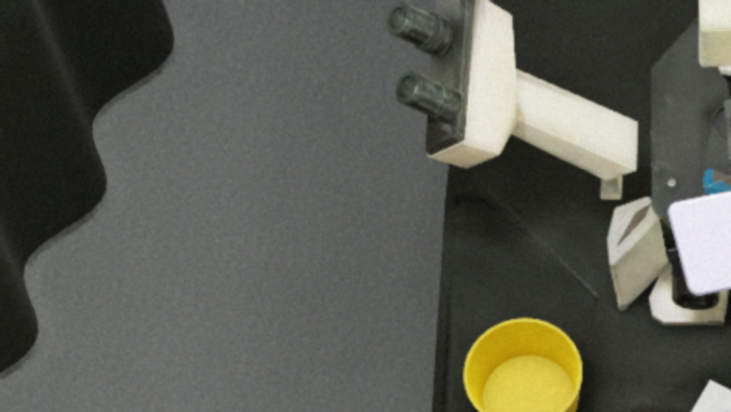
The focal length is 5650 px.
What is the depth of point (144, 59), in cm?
557.4
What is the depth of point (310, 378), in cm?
550.9
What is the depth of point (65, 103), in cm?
536.0
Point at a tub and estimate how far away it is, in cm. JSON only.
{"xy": [516, 364], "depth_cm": 470.7}
